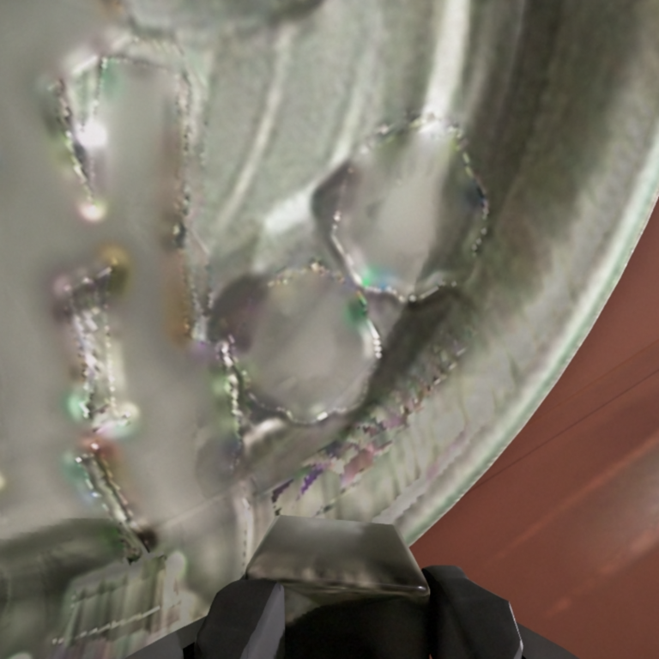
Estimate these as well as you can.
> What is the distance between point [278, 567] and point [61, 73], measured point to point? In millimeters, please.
89
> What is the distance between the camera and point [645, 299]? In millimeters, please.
131
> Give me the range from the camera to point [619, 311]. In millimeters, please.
132
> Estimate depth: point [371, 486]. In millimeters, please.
123
